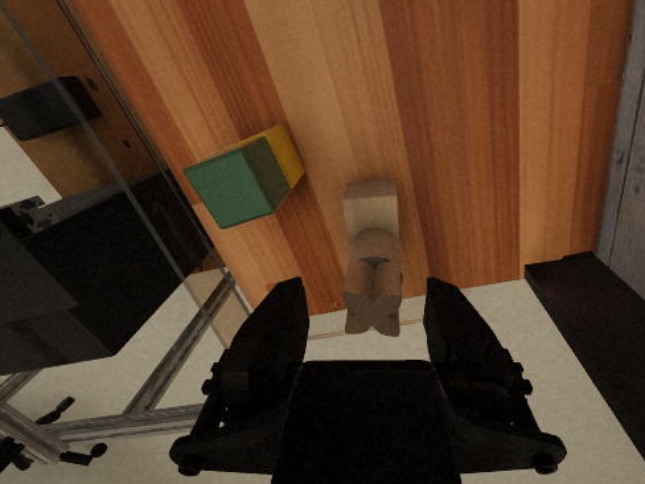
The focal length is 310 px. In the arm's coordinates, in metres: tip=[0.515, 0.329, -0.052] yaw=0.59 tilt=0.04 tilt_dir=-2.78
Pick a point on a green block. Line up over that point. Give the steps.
Green block: at (263, 187)
Spot straight below the gripper: (369, 276)
Gap right in the picture ≈ -0.044 m
Gap up in the picture ≈ 0.043 m
Picture right, in the arm's axes = (cos(yaw), sin(yaw)) = (cos(0.59), sin(0.59)) = (0.831, 0.556)
Picture up, in the arm's axes = (-sin(yaw), cos(yaw)) = (-0.556, 0.831)
Move = gap right × picture right + gap up × picture up = -0.044 × (0.831, 0.556) + 0.043 × (-0.556, 0.831) = (-0.060, 0.011) m
New position = tip + move = (0.515, 0.329) + (-0.060, 0.011) = (0.455, 0.340) m
Distance to move = √((-0.060)² + 0.011²) = 0.061 m
Lined up before the move (within 0.02 m)? 0.061 ≥ 0.02, so no
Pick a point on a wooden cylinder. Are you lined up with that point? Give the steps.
Wooden cylinder: at (374, 243)
Spot straight below the gripper: (369, 276)
Gap right in the picture ≈ 0.002 m
Gap up in the picture ≈ 0.012 m
Picture right, in the arm's axes = (cos(yaw), sin(yaw)) = (cos(0.59), sin(0.59)) = (0.831, 0.556)
Picture up, in the arm's axes = (-sin(yaw), cos(yaw)) = (-0.556, 0.831)
Move = gap right × picture right + gap up × picture up = 0.002 × (0.831, 0.556) + 0.012 × (-0.556, 0.831) = (-0.005, 0.011) m
New position = tip + move = (0.515, 0.329) + (-0.005, 0.011) = (0.510, 0.340) m
Distance to move = √((-0.005)² + 0.011²) = 0.012 m
Lined up (within 0.02 m)? 0.012 < 0.02, so yes
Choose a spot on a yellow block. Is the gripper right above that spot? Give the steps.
Yellow block: at (279, 138)
Spot straight below the gripper: (369, 276)
Gap right in the picture ≈ -0.047 m
Gap up in the picture ≈ 0.054 m
Picture right, in the arm's axes = (cos(yaw), sin(yaw)) = (cos(0.59), sin(0.59)) = (0.831, 0.556)
Picture up, in the arm's axes = (-sin(yaw), cos(yaw)) = (-0.556, 0.831)
Move = gap right × picture right + gap up × picture up = -0.047 × (0.831, 0.556) + 0.054 × (-0.556, 0.831) = (-0.069, 0.019) m
New position = tip + move = (0.515, 0.329) + (-0.069, 0.019) = (0.446, 0.348) m
Distance to move = √((-0.069)² + 0.019²) = 0.072 m
Lined up (within 0.02 m)? 0.072 ≥ 0.02, so no
